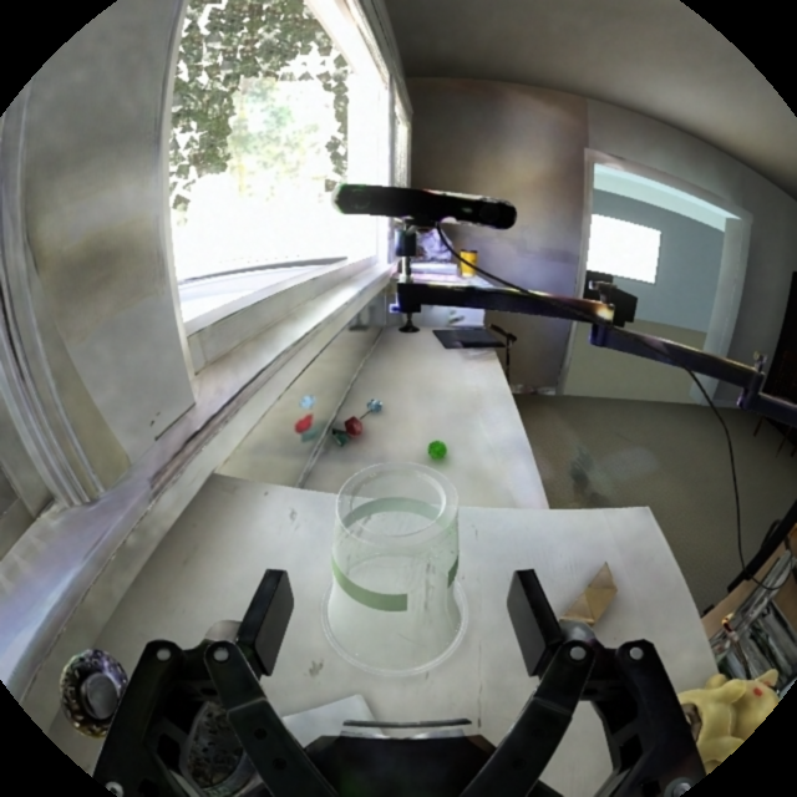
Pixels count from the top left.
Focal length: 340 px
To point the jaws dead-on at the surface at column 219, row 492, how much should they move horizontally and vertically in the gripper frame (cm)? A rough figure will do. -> left: 17 / down: 6
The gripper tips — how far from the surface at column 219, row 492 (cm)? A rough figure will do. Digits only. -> 23
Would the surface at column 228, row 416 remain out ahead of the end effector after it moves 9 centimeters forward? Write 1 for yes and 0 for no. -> 1
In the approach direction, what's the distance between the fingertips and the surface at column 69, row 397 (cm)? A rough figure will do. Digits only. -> 3
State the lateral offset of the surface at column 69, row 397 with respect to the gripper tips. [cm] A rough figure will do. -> left: 21
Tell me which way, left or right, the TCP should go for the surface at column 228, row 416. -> left
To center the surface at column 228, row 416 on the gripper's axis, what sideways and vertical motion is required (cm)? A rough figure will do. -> left: 16 / up: 1
